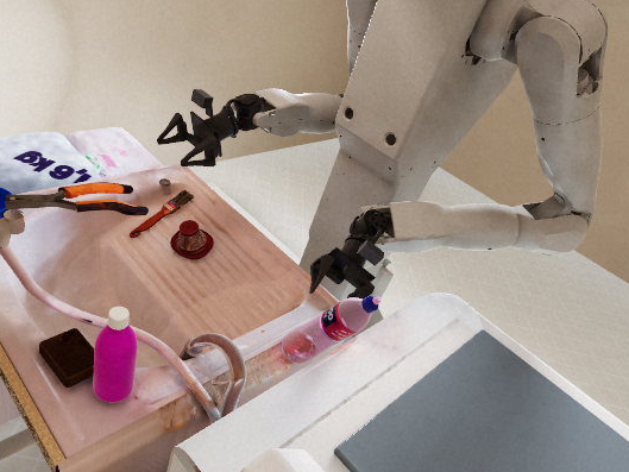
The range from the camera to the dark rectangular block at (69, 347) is 80.2 cm.
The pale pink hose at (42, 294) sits 79.8 cm from the camera.
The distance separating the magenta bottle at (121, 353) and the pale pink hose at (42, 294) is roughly 20.8 cm.
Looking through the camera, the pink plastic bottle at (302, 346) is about 93.3 cm away.
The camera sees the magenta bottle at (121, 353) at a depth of 71.1 cm.
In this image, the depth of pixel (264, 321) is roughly 110.7 cm.
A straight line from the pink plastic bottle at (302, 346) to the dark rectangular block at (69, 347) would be 41.1 cm long.
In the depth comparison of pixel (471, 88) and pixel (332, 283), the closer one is pixel (471, 88).
